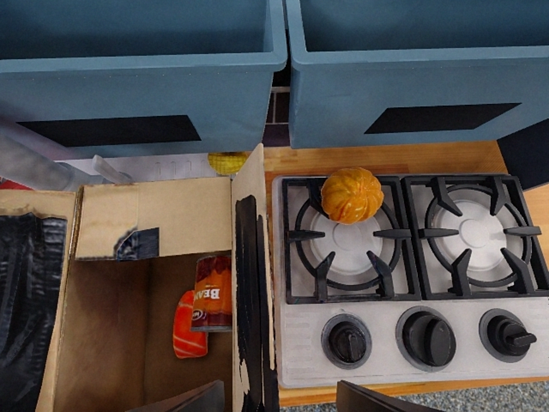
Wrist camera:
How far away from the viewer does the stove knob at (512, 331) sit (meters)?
roughly 0.237 meters

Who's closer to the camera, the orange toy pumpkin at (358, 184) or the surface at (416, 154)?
the orange toy pumpkin at (358, 184)

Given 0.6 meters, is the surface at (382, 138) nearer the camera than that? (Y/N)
Y

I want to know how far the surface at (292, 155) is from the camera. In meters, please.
roughly 0.314 meters

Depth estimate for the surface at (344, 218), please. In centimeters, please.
roughly 23.3 centimeters

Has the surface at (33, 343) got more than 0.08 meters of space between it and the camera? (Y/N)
Y

